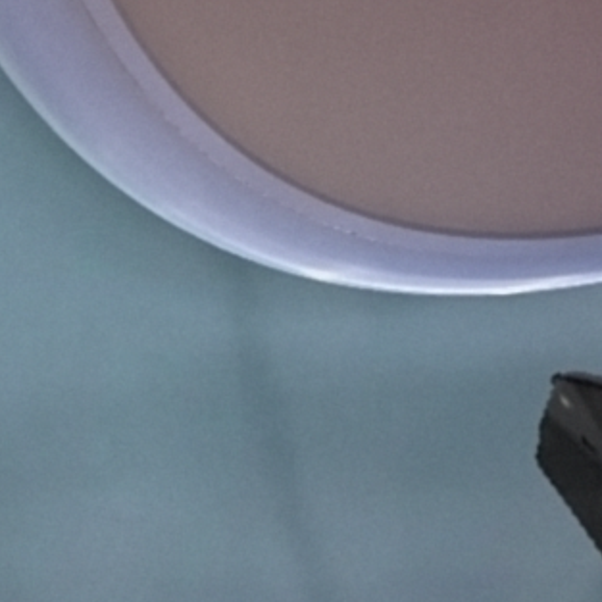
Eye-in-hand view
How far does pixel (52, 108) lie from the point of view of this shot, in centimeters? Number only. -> 9.1
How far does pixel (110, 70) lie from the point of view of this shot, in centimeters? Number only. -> 7.9
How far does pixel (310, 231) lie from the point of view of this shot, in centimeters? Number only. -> 11.1
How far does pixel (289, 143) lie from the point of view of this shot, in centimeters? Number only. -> 9.6
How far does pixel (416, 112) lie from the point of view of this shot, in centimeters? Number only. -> 9.8
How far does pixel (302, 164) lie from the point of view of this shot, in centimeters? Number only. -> 10.0
